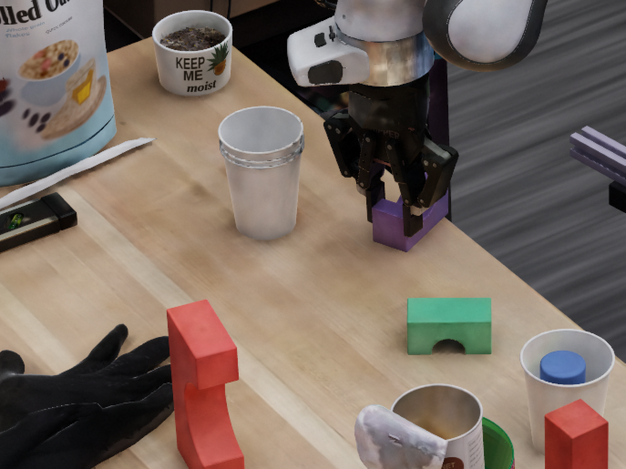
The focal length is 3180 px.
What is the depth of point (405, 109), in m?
2.846
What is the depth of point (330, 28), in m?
2.811
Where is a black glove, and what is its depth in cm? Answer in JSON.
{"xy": [79, 433], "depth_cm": 273.0}
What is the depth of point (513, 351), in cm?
282.1
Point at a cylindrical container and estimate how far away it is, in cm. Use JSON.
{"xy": [445, 443], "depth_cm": 253.8}
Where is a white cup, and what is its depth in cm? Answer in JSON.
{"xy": [239, 133], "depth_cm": 298.0}
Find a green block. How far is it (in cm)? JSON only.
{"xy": [431, 321], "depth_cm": 280.3}
